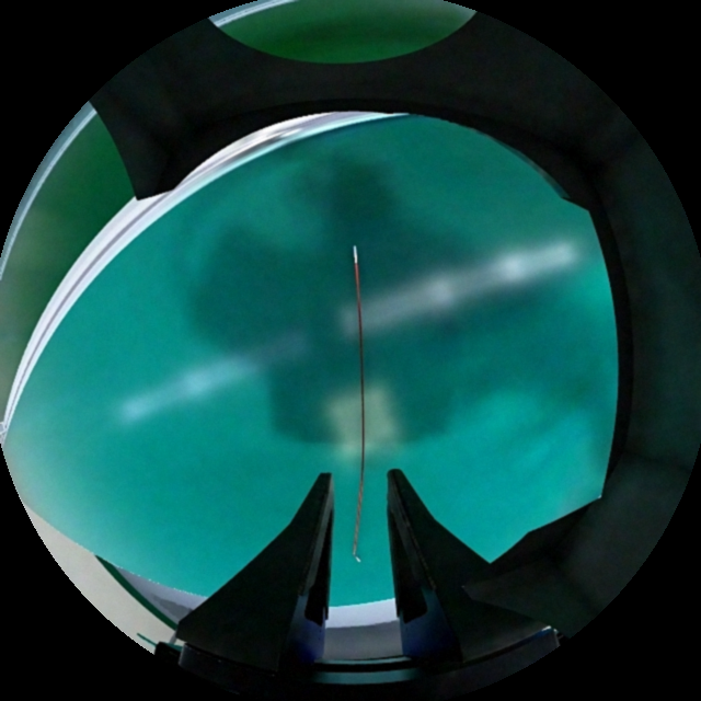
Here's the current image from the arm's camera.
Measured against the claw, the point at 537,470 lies right.
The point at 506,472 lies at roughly 5.7 inches from the camera.
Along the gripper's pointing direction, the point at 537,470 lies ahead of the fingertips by 1.2 inches.
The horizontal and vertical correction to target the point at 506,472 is 4.4 inches to the right and 2.1 inches down.
